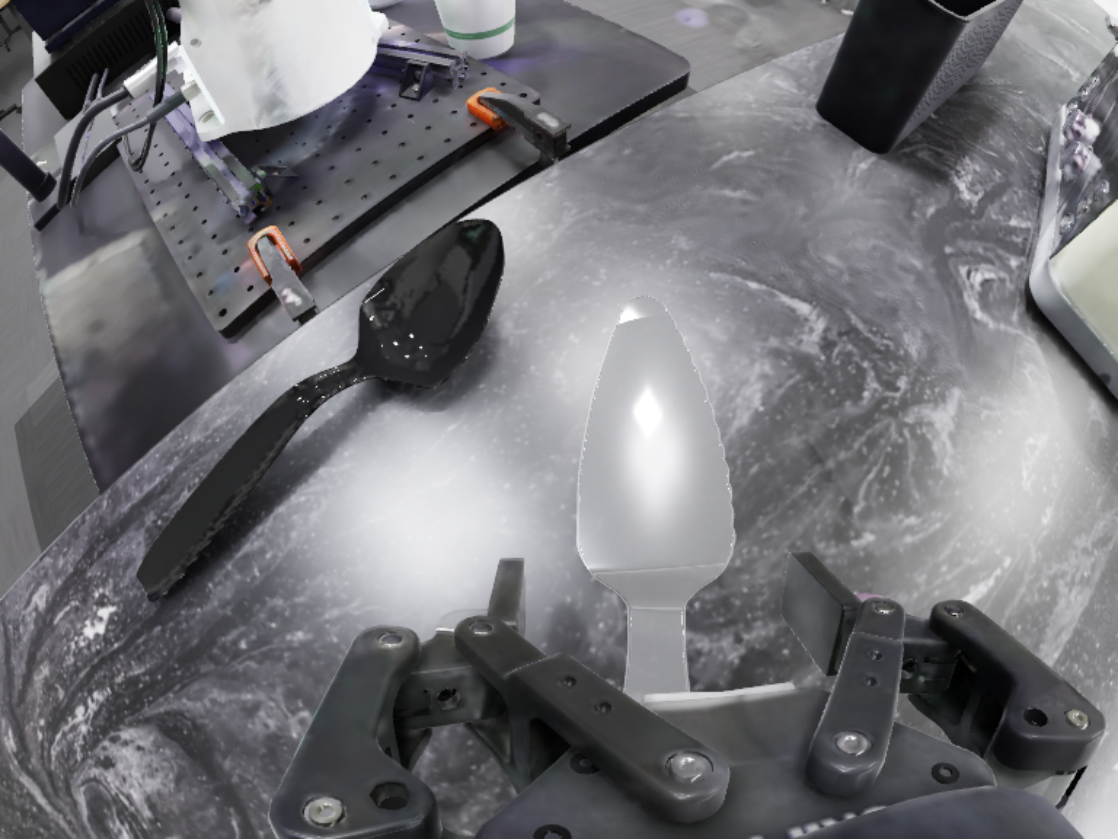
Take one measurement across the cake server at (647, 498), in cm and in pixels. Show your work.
Physical size ≈ 5.8 cm
Endpoints: (578, 498), (732, 498)
Size in pixels = 732 - 578 = 154 px
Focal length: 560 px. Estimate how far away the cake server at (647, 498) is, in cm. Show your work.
Depth = focal length * physical size / size in pixels = 560 * 5.8 / 154 = 21.1 cm
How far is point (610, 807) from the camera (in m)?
0.07
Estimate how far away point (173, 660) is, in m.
0.19
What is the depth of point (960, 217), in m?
0.27
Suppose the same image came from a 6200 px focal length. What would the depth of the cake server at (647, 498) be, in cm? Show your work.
Depth = focal length * physical size / size in pixels = 6200 * 5.8 / 154 = 233.5 cm
